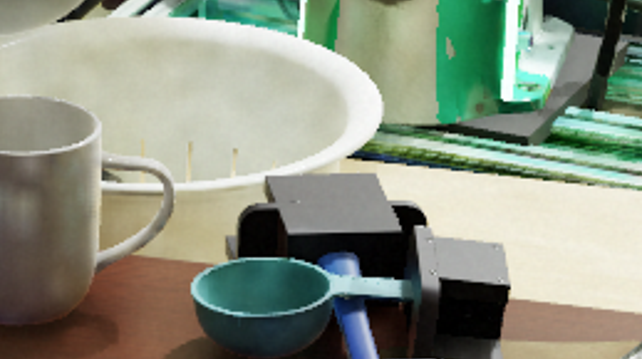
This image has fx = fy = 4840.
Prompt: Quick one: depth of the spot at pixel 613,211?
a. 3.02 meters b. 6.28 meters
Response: a

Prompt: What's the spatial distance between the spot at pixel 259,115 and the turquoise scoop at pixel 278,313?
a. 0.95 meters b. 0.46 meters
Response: b

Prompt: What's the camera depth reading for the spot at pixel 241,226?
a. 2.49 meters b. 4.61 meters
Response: a

